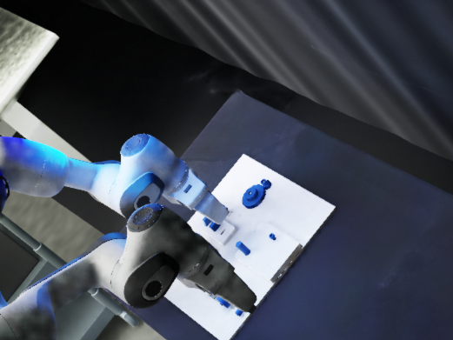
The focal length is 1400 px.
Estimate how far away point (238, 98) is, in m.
3.52
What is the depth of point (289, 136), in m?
3.31
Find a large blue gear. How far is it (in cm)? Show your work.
Location: (256, 200)
Endpoints: (244, 206), (262, 187)
Span in the image = √((262 - 244)² + (206 - 187)²) = 26 px
Physical span ≈ 5.9 cm
Distance from the camera = focal length × physical span / span in the image = 1400 × 5.9 / 26 = 317.7 cm
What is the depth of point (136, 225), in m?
2.45
